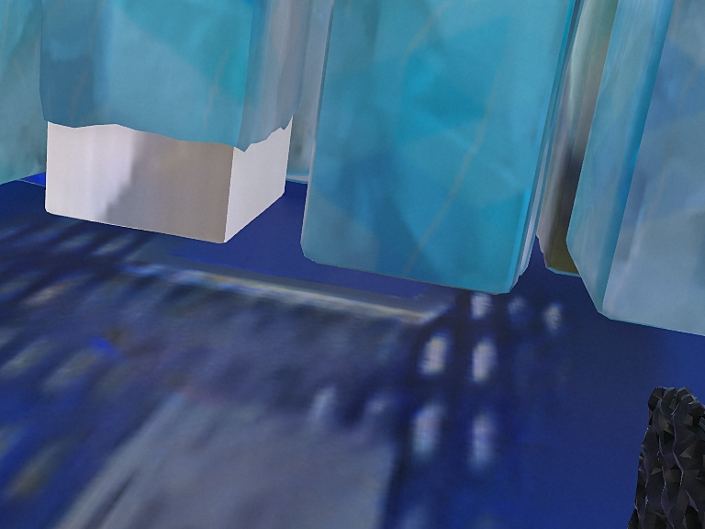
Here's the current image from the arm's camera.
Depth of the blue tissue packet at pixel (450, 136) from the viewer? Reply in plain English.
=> About 237 mm.
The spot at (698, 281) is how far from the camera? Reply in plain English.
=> 237 mm, roughly.
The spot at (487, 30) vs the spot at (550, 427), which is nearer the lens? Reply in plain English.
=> Should be the spot at (487, 30).
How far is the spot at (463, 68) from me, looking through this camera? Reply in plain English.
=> Around 232 mm.
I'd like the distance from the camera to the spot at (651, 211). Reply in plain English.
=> 234 mm, roughly.
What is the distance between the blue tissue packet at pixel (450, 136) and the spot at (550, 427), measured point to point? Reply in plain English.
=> Roughly 108 mm in a straight line.
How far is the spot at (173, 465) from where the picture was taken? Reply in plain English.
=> The spot at (173, 465) sits about 230 mm away.
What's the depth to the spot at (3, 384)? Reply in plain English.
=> Looks like 261 mm.
